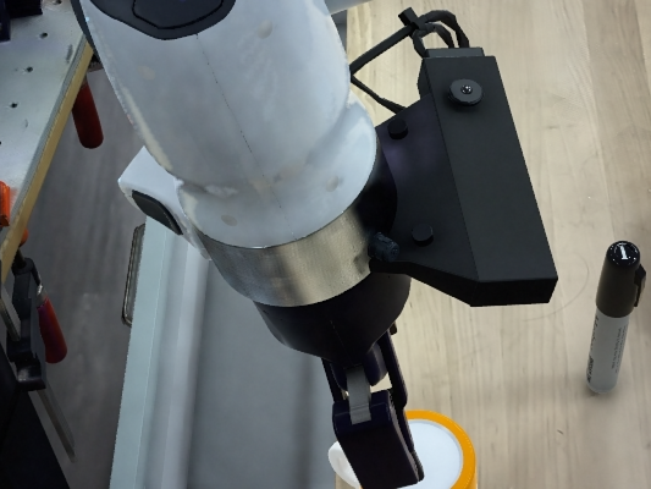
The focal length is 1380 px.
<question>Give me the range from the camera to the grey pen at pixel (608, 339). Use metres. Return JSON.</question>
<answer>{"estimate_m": 0.837}</answer>
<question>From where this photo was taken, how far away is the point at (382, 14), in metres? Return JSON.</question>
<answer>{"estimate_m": 1.127}</answer>
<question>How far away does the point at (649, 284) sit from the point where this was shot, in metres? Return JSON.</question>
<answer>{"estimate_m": 0.942}</answer>
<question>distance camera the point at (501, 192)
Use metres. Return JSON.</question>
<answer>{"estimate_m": 0.599}</answer>
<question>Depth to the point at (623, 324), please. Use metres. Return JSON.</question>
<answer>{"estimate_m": 0.827}</answer>
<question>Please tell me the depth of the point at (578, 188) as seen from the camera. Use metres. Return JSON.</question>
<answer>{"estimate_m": 0.998}</answer>
